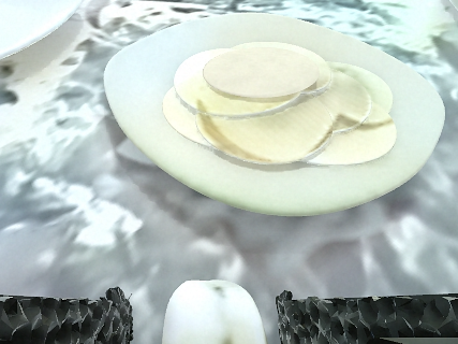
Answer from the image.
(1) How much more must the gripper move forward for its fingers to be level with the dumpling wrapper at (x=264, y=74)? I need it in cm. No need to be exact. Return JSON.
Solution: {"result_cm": 8}
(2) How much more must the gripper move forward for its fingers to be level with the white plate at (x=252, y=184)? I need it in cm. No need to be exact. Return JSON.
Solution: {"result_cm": 4}
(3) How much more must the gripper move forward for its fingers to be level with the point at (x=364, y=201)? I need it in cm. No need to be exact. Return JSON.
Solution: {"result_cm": 3}
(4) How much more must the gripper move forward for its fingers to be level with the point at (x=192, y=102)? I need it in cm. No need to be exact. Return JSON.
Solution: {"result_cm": 8}
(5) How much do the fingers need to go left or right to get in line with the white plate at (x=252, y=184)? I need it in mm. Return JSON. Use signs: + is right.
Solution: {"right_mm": 24}
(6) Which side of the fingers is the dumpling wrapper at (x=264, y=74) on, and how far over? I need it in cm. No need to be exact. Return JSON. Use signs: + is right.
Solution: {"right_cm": 4}
